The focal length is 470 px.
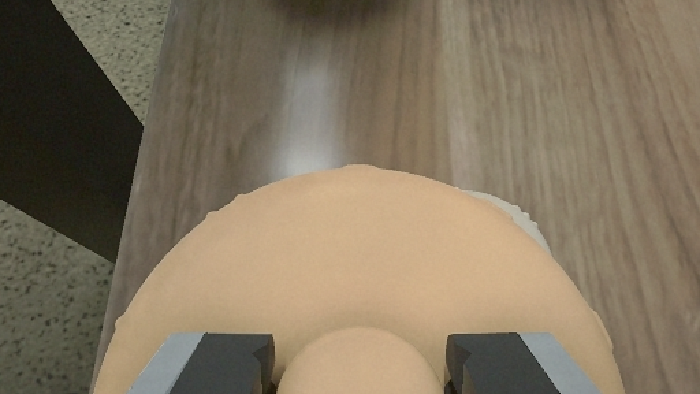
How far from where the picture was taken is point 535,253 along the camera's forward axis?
0.09 meters

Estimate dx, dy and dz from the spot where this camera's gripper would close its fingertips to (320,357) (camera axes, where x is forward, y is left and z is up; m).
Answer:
(-0.004, 0.006, 0.003)

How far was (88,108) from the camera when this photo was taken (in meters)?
0.56

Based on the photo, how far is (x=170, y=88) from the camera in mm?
174

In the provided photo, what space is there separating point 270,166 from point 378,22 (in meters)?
0.07

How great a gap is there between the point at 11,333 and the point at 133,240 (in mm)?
1061

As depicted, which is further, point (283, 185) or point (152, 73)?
point (152, 73)

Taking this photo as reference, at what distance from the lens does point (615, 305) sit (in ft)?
0.48

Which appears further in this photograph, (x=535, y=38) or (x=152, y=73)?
(x=152, y=73)

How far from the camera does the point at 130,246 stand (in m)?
0.15

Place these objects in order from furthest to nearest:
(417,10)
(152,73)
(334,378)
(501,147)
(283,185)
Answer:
(152,73) > (417,10) > (501,147) > (283,185) > (334,378)

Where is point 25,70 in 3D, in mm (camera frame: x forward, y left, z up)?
(445, 304, 119)

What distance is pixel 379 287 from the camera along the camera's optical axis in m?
0.08

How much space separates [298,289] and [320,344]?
0.01 meters

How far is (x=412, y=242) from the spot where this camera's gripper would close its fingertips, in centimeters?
2.5

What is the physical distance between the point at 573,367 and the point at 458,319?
0.95 inches

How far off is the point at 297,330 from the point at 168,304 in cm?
2.3

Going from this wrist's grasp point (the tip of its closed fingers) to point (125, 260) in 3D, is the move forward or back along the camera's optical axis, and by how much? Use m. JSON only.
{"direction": "forward", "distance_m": 0.074}

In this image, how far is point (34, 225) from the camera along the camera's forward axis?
105.8 centimetres

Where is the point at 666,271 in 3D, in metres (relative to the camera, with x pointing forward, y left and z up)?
(0.151, -0.101, -0.024)

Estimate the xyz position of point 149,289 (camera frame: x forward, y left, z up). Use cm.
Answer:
(8.5, 3.6, -1.7)

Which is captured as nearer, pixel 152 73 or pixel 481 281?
pixel 481 281

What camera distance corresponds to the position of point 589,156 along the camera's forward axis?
0.17 m

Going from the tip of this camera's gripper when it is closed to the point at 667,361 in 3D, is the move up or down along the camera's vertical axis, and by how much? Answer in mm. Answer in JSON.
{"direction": "down", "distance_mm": 22}

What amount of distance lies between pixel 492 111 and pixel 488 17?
1.74 inches

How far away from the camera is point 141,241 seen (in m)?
0.15

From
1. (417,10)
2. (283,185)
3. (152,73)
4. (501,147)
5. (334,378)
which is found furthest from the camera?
(152,73)
